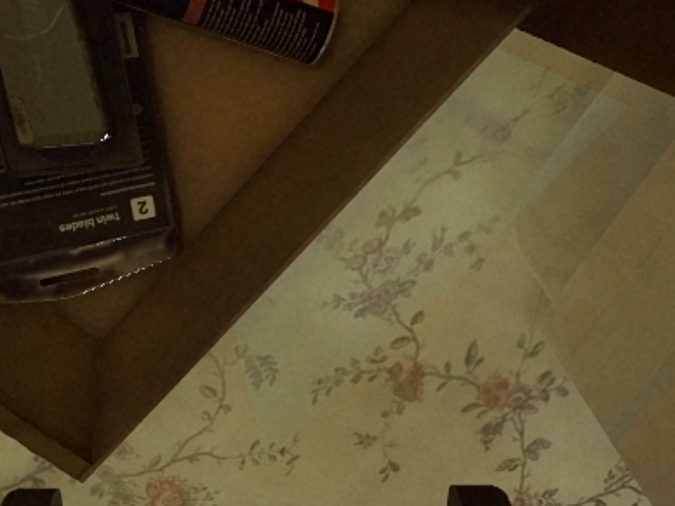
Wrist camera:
the spot at pixel (60, 322) → the spot at pixel (637, 21) length (mm)	278
the spot at pixel (209, 299) distance to camera (mm)	318
range the spot at pixel (25, 426) to the spot at pixel (220, 18) (mm)	177
